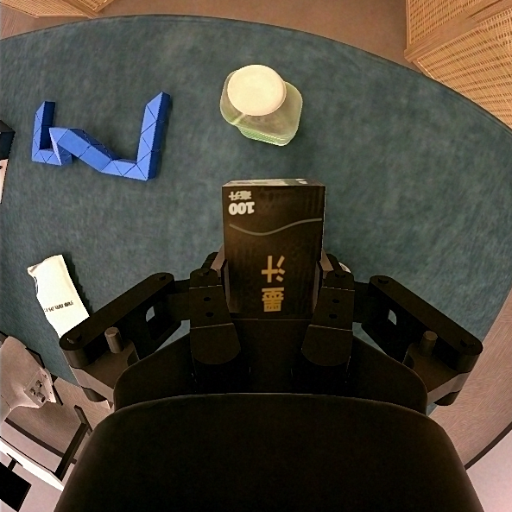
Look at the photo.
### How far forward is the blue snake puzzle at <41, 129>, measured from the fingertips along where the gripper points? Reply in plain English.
About 5.7 inches, forward only.

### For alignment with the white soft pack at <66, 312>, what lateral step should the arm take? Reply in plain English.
Approximately 13.1 inches left.

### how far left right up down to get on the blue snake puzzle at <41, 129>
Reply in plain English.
It needs 12.3 inches left and 4.8 inches up.

